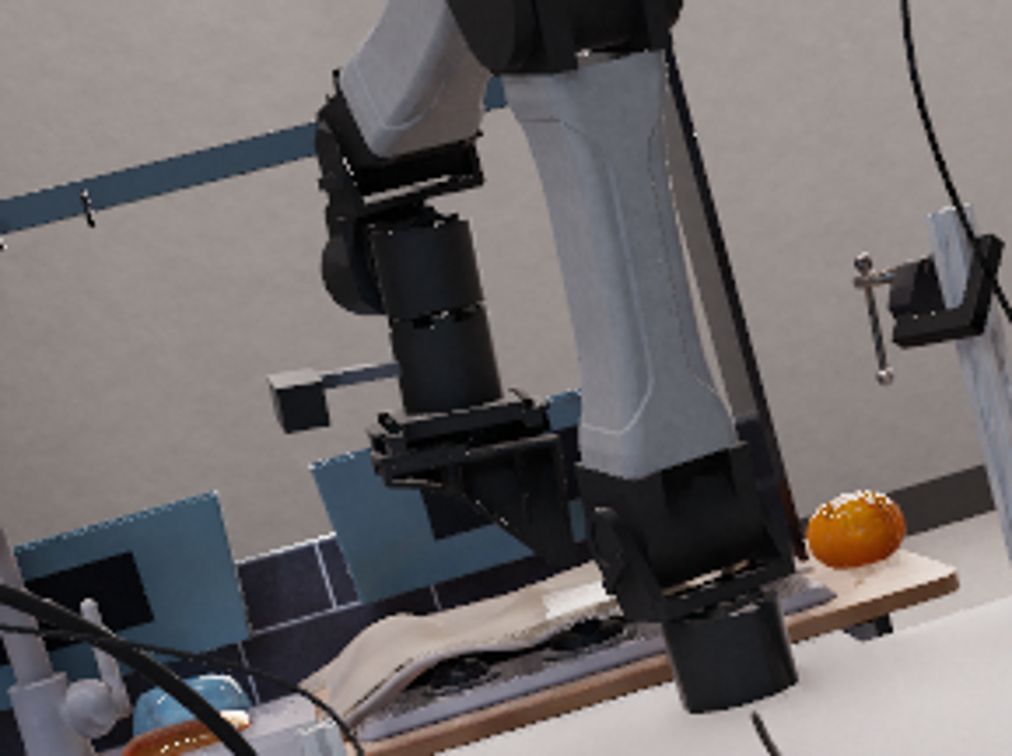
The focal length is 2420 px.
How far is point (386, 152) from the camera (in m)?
1.29
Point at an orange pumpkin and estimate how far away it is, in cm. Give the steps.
Position in the image: (845, 519)
Endpoints: (809, 541), (902, 518)
Size in pixels = √((902 − 809)² + (541 − 518)²) = 96 px
Physical size ≈ 6.3 cm
Distance = focal length × physical size ÷ size in pixels = 2420 × 6.3 ÷ 96 = 158.8 cm
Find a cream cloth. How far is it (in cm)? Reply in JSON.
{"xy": [555, 600], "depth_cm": 153.1}
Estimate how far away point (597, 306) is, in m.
1.15
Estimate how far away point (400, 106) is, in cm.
126.3
